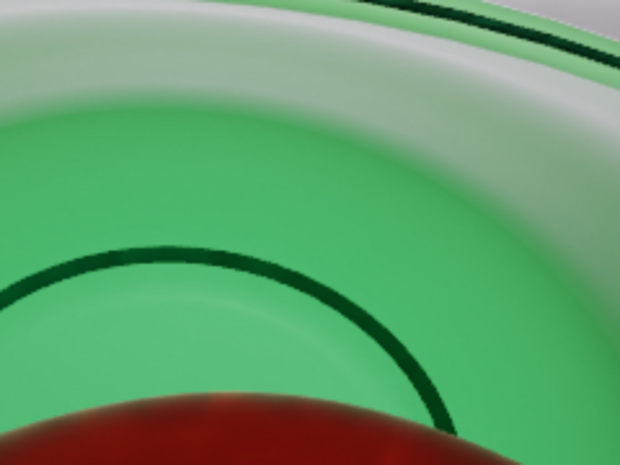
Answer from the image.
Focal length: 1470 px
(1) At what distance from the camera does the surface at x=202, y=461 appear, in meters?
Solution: The surface at x=202, y=461 sits about 0.101 m away.
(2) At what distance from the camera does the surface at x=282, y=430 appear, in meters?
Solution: The surface at x=282, y=430 sits about 0.104 m away.
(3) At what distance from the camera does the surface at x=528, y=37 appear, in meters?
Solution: The surface at x=528, y=37 sits about 0.065 m away.
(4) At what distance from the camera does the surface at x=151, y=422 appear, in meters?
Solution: The surface at x=151, y=422 sits about 0.104 m away.
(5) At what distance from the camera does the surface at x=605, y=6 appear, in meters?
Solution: The surface at x=605, y=6 sits about 0.150 m away.
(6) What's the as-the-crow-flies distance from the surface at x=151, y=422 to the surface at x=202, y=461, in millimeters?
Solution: approx 6 mm
